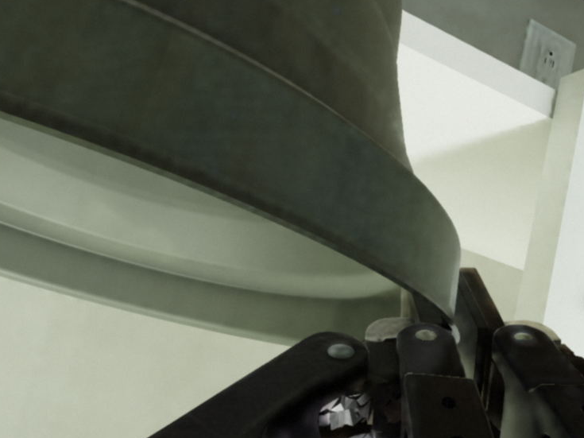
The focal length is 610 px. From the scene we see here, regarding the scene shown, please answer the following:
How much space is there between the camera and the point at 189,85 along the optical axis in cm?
8.4

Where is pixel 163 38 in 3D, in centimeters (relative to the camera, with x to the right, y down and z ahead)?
(-1.7, -2.4, 8.4)

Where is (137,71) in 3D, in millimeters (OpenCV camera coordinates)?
(-20, -19, 81)

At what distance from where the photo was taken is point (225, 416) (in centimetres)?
10.1

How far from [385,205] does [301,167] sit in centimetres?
2.0

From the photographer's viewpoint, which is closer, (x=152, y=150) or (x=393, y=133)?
(x=152, y=150)

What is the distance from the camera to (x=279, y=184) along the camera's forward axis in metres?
0.088

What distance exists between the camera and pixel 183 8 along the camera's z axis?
0.098 m

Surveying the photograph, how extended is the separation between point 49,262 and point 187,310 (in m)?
0.063

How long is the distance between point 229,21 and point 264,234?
0.159 meters

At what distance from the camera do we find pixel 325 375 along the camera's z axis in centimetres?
11.2

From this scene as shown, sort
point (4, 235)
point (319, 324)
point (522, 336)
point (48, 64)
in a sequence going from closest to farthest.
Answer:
point (48, 64), point (522, 336), point (319, 324), point (4, 235)

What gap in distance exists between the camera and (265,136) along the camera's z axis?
88 millimetres

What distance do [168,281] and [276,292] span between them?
5.2 centimetres

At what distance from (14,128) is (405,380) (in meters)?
0.205

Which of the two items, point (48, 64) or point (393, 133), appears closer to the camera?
point (48, 64)

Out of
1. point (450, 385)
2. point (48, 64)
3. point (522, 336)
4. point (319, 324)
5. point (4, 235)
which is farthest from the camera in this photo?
point (4, 235)

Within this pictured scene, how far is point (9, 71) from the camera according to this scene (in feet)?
0.248

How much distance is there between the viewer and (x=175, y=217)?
0.270 meters

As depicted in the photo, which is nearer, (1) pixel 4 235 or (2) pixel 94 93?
(2) pixel 94 93

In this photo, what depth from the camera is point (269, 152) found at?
0.088 m

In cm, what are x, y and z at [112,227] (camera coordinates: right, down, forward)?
(-7.8, 0.4, 27.2)

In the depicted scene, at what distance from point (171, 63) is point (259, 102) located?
0.013 meters
